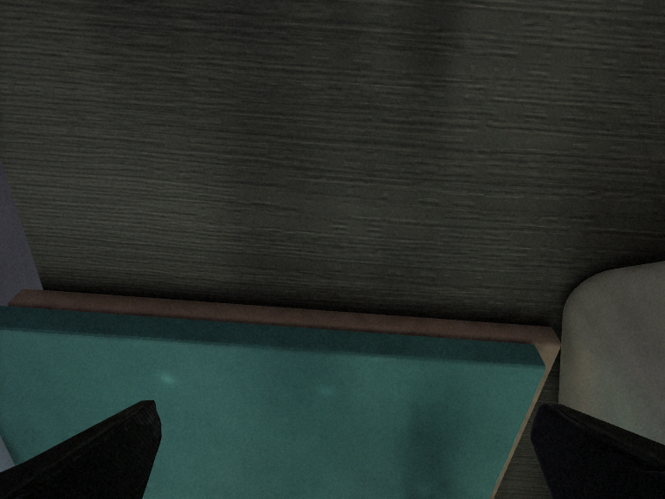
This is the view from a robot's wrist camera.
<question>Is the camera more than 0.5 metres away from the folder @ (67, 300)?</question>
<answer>no</answer>
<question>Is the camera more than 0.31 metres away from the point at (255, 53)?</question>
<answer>no</answer>
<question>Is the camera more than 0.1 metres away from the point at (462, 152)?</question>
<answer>yes</answer>
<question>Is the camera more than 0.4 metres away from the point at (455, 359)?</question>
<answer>no</answer>
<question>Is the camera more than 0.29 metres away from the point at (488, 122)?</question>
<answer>no</answer>
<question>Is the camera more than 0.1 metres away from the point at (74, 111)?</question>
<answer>yes</answer>
